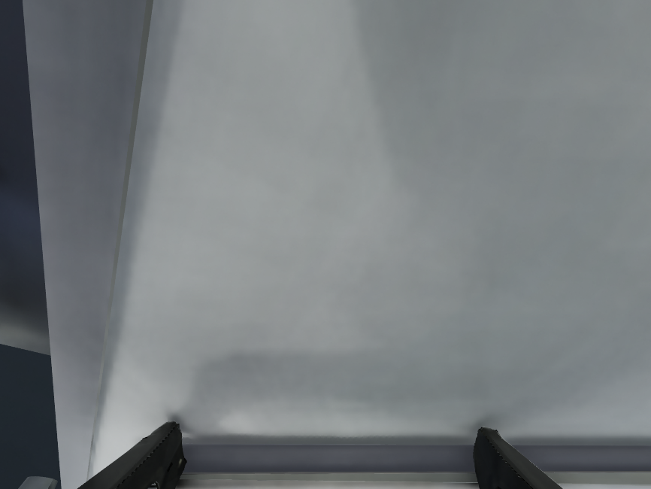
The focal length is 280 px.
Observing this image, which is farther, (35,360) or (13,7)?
(35,360)

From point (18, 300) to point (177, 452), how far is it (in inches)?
8.16

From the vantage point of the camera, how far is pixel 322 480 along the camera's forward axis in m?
0.083

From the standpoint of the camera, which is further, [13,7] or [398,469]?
[13,7]

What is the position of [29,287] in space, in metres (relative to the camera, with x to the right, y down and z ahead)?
(-0.193, 0.030, 0.199)

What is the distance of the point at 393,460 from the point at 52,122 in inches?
4.40

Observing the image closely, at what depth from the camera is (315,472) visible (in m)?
0.086

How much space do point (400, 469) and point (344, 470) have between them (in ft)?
0.059

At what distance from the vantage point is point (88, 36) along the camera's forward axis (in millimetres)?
28

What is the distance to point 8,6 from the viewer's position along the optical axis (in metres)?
0.112

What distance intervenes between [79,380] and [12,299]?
0.690ft

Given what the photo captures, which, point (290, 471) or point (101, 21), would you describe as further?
point (290, 471)

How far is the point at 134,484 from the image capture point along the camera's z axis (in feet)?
0.217

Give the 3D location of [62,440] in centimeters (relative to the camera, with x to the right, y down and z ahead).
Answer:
(-8.1, 6.2, 9.1)

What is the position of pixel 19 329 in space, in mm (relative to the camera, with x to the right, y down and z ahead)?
(-230, 67, 228)

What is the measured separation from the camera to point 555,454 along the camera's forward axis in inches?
3.39

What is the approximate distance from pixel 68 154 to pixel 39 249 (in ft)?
0.654

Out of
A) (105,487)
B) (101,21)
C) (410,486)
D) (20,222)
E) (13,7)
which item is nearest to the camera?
(101,21)

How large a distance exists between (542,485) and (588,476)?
44mm

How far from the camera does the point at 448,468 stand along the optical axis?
8.5cm

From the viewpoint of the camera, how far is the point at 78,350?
6.0cm

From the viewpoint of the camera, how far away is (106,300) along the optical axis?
50mm

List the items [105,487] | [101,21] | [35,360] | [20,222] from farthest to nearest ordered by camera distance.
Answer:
1. [35,360]
2. [20,222]
3. [105,487]
4. [101,21]
